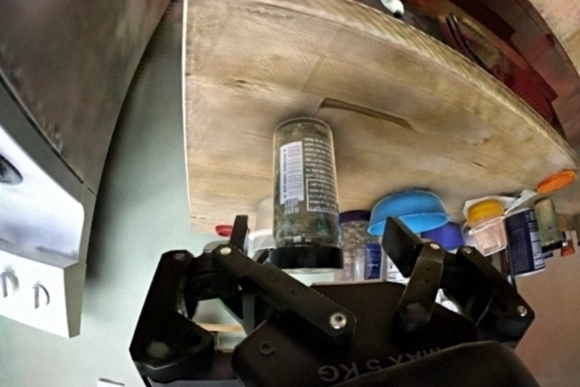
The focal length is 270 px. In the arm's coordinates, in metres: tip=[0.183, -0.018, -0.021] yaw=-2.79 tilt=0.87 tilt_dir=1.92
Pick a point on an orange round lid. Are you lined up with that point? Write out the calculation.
Orange round lid: pixel (553, 186)
Where the gripper would land, going straight down: (310, 124)
Gap right in the image: about 0.434 m
Gap up in the image: about -0.065 m
Image right, in the arm's axes = (cos(yaw), sin(yaw)) = (cos(-2.79), sin(-2.79)) = (-0.939, -0.344)
Image up, in the arm's axes = (-sin(yaw), cos(yaw)) = (0.344, -0.939)
Move = gap right * image right + gap up * image up = 0.434 * (-0.939, -0.344) + (-0.065) * (0.344, -0.939) = (-0.430, -0.088) m
Target = tip + move = (0.183, -0.018) + (-0.430, -0.088) = (-0.247, -0.106) m
Distance to move = sqrt((-0.430)^2 + (-0.088)^2) = 0.439 m
Lined up (within 0.02 m)? 0.439 >= 0.02, so no
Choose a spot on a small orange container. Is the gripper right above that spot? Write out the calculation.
Small orange container: pixel (482, 207)
Where the gripper would land, going straight down: (310, 124)
Gap right in the image: about 0.315 m
Gap up in the image: about -0.150 m
Image right, in the arm's axes = (cos(yaw), sin(yaw)) = (cos(-2.79), sin(-2.79)) = (-0.939, -0.344)
Image up, in the arm's axes = (-sin(yaw), cos(yaw)) = (0.344, -0.939)
Move = gap right * image right + gap up * image up = 0.315 * (-0.939, -0.344) + (-0.150) * (0.344, -0.939) = (-0.347, 0.032) m
Target = tip + move = (0.183, -0.018) + (-0.347, 0.032) = (-0.164, 0.014) m
Distance to move = sqrt((-0.347)^2 + 0.032^2) = 0.348 m
Lined up (within 0.02 m)? 0.348 >= 0.02, so no
